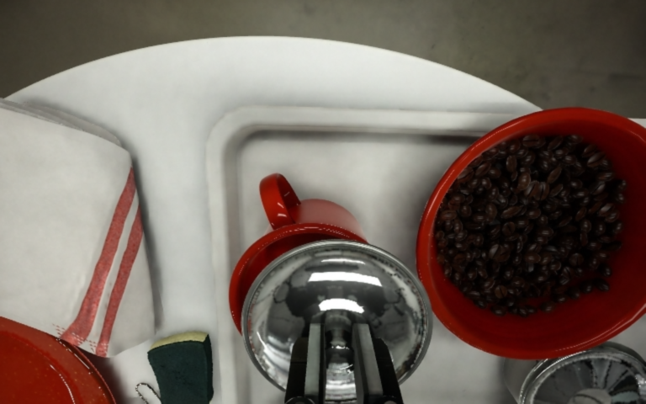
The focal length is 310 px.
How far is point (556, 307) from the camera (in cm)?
22.3
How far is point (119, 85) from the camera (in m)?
0.221
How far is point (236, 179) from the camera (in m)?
0.227
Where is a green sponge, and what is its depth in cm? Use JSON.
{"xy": [183, 370], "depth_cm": 26.1}
